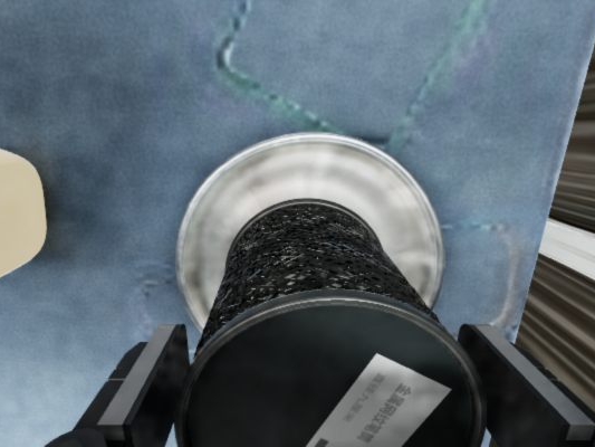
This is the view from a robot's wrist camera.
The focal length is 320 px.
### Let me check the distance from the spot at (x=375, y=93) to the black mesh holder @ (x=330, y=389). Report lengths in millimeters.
~131 mm

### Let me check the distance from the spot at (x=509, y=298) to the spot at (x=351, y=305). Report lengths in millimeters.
~162 mm

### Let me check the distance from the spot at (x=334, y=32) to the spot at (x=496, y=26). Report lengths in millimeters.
~73 mm

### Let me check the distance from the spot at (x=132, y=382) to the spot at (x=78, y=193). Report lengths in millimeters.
~129 mm

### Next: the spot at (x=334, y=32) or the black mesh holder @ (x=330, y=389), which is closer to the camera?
the black mesh holder @ (x=330, y=389)

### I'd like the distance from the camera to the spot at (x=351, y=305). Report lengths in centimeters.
~7.5 cm

